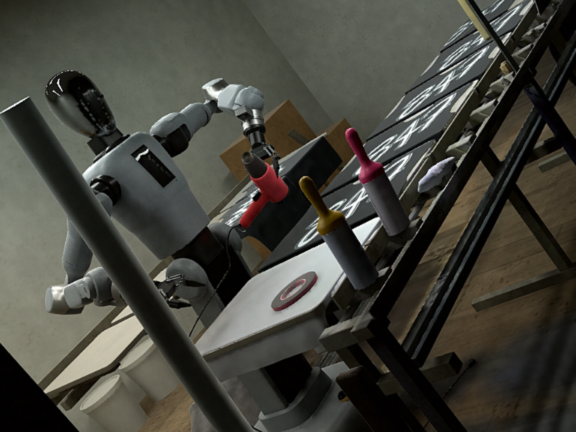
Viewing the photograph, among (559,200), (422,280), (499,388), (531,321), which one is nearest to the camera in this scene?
(499,388)

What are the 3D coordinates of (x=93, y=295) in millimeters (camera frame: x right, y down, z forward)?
(-537, 220, 2327)

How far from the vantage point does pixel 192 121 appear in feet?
9.45

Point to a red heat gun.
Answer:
(274, 191)

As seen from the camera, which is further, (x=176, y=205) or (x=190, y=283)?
(x=176, y=205)

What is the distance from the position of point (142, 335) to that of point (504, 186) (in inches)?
54.14

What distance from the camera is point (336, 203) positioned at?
2.71 m

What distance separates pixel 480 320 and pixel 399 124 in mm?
813

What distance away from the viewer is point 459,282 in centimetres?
224.0

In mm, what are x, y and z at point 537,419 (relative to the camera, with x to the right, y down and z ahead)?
(725, 592, 2451)

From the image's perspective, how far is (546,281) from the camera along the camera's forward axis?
3.08 metres

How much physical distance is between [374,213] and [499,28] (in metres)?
1.49

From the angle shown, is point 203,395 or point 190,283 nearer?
point 203,395

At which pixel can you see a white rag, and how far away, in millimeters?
(442,170), 2230 millimeters

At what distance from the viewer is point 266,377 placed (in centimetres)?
275.6

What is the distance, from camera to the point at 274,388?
109.04 inches

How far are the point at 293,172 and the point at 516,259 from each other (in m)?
1.08

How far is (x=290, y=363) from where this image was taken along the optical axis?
284.2 cm

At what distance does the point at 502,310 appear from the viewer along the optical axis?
3.17 m

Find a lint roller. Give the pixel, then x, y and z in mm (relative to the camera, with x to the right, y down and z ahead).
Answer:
[352,253], at (143, 84, 1882)
